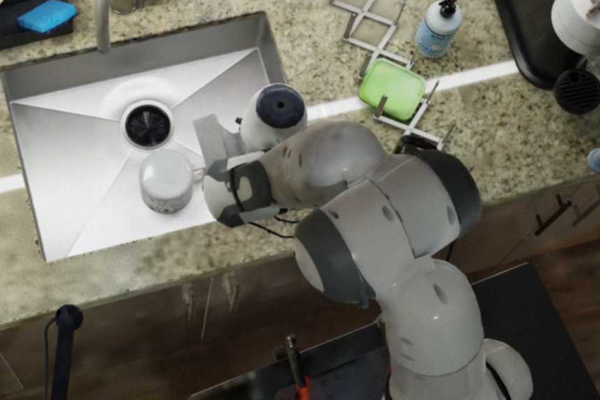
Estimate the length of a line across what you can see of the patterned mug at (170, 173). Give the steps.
Physical size ≈ 12.6 cm
Edge pixels: (156, 212), (179, 152)
Apparent size = √((179 − 156)² + (212 − 152)²) = 64 px
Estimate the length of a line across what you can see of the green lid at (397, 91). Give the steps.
Physical size ≈ 11.4 cm
Edge pixels: (365, 75), (419, 102)
Apparent size = √((419 − 365)² + (102 − 75)²) = 60 px
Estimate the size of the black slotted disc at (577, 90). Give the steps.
Physical size ≈ 8.7 cm
Edge pixels: (558, 78), (598, 105)
Apparent size = √((598 − 558)² + (105 − 78)²) = 48 px
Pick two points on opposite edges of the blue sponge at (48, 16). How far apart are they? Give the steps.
Physical size ≈ 9.9 cm
Edge pixels: (24, 30), (71, 4)
Apparent size = √((71 − 24)² + (30 − 4)²) = 54 px
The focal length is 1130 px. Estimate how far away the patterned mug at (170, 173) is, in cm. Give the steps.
Distance from the camera = focal length × physical size / apparent size = 1130 × 12.6 / 64 = 222.5 cm
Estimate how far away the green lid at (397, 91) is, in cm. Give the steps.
Distance from the camera = focal length × physical size / apparent size = 1130 × 11.4 / 60 = 214.7 cm
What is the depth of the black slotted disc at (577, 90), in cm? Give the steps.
Distance from the camera = focal length × physical size / apparent size = 1130 × 8.7 / 48 = 204.8 cm
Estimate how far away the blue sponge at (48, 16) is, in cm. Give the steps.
Distance from the camera = focal length × physical size / apparent size = 1130 × 9.9 / 54 = 207.2 cm
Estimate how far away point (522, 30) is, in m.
2.15
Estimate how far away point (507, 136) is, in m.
2.13
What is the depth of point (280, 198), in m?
1.43
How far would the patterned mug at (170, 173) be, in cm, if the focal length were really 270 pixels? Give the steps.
Distance from the camera = focal length × physical size / apparent size = 270 × 12.6 / 64 = 53.2 cm
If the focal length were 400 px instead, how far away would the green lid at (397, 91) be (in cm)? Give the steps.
Distance from the camera = focal length × physical size / apparent size = 400 × 11.4 / 60 = 76.0 cm
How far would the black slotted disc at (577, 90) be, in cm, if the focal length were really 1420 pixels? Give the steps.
Distance from the camera = focal length × physical size / apparent size = 1420 × 8.7 / 48 = 257.4 cm
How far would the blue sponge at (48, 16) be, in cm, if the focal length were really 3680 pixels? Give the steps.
Distance from the camera = focal length × physical size / apparent size = 3680 × 9.9 / 54 = 674.7 cm
